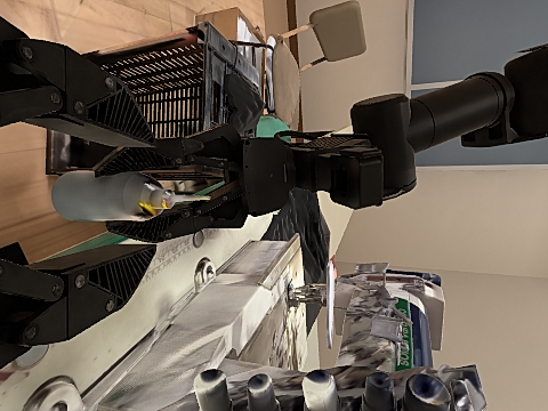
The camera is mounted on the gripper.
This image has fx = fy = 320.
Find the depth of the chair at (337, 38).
Around 152.5 centimeters.
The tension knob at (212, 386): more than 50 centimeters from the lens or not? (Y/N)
N.
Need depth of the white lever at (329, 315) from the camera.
Around 33.4 centimeters.
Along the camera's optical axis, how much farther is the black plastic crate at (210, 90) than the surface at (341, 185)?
Around 48.5 centimeters.
